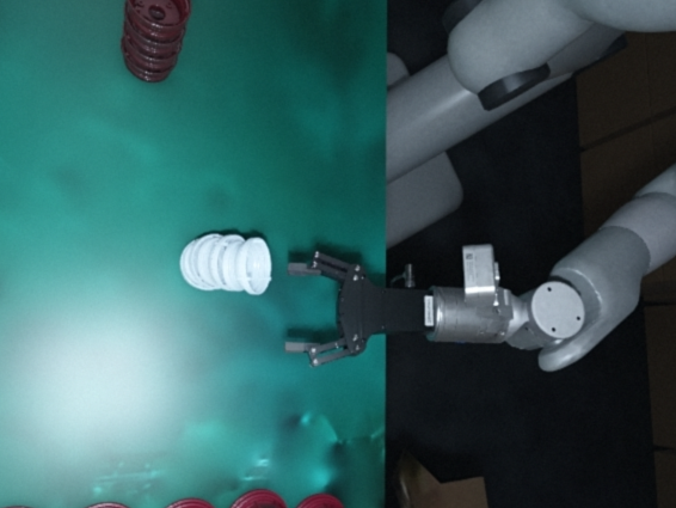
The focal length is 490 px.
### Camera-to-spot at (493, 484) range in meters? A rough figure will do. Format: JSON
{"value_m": 1.59}

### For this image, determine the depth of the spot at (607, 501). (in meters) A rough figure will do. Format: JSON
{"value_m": 1.81}

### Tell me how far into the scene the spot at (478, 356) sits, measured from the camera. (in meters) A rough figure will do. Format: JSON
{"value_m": 1.66}

